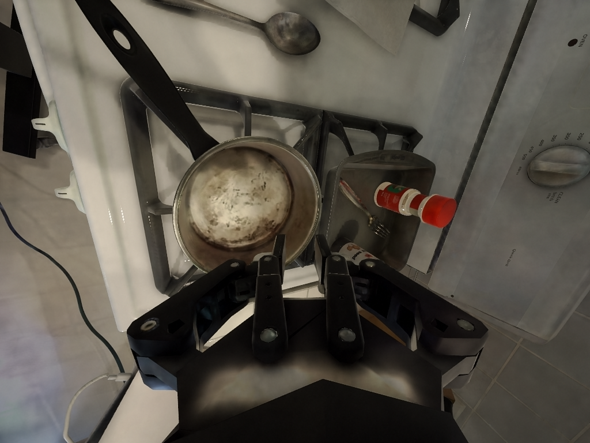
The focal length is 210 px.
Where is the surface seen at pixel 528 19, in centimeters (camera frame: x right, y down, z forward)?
(35.5, -30.7, 31.5)

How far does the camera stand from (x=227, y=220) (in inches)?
10.47

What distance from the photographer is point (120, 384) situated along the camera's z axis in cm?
132.6

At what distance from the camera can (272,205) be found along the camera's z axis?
0.29m

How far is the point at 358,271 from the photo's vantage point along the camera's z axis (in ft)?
0.39

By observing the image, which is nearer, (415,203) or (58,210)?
(415,203)

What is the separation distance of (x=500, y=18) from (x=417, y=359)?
54.7 centimetres

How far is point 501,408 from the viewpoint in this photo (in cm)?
44.6

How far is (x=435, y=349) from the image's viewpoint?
0.07m

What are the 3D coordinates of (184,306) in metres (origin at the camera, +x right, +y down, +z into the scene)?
(-0.046, 0.035, 0.087)

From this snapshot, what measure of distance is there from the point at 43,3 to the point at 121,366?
64.5 cm

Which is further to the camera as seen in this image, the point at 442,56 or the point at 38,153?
the point at 38,153

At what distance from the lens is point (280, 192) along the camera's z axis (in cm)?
28.7

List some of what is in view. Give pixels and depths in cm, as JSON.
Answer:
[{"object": "stove dial", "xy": [546, 170], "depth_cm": 27.3}, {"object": "red lid spice bottle", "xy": [401, 196], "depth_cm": 32.9}, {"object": "metal fork", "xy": [347, 192], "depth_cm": 33.8}, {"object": "small saucepan", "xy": [222, 220], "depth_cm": 26.3}, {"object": "metal spoon", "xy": [282, 26], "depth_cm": 24.2}, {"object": "stove grate", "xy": [446, 21], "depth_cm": 33.5}]

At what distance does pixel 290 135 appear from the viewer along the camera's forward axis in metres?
0.33

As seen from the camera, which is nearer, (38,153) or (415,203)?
(415,203)

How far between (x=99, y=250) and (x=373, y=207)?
15.78 inches

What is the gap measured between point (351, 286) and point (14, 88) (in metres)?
1.15
